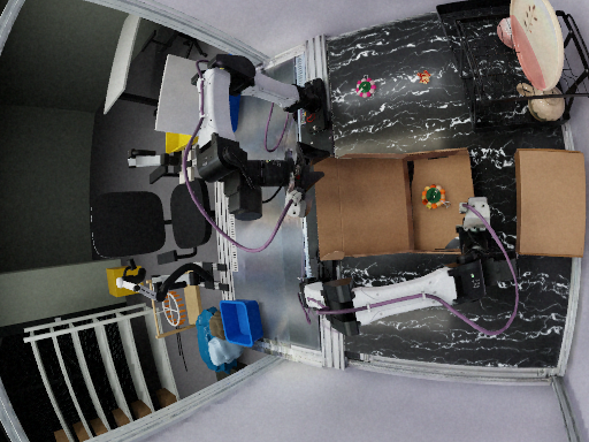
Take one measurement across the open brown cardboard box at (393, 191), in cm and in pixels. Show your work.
Physical size ≈ 25.8 cm
Edges: (392, 153), (397, 253)
Size in pixels = √((397 - 392)² + (253 - 153)²) = 100 px
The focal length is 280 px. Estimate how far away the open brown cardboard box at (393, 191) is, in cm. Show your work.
Depth = focal length × physical size / size in pixels = 280 × 25.8 / 100 = 72.2 cm
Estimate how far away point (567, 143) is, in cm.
52.8
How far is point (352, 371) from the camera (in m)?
0.97
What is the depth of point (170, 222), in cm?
199.2
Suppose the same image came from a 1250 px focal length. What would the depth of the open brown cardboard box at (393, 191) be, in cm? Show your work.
Depth = focal length × physical size / size in pixels = 1250 × 25.8 / 100 = 322.5 cm
